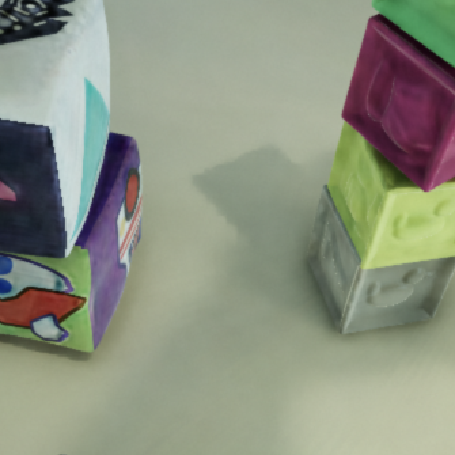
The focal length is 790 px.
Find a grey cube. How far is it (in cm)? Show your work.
Position in the image: (404, 284)
Edges: (308, 246), (435, 313)
Size in the image = √((435 − 308)² + (313 − 246)²) = 144 px
Real size ≈ 7.7 cm
Distance = focal length × real size / size in the image = 790 × 7.7 / 144 = 42.2 cm
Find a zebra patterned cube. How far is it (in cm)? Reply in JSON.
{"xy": [8, 131], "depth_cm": 25.6}
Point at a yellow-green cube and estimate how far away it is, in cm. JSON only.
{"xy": [393, 216], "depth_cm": 34.7}
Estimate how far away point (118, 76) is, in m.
0.53
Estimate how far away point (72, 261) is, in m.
0.32
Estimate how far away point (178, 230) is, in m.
0.44
